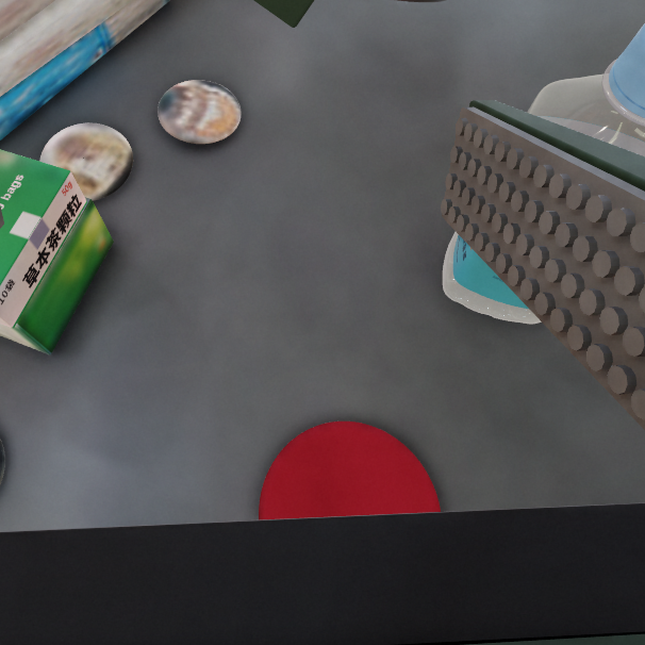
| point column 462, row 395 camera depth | 31 centimetres |
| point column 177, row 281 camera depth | 32 centimetres |
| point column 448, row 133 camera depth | 37 centimetres |
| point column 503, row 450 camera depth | 30 centimetres |
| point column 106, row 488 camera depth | 27 centimetres |
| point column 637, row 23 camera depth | 42 centimetres |
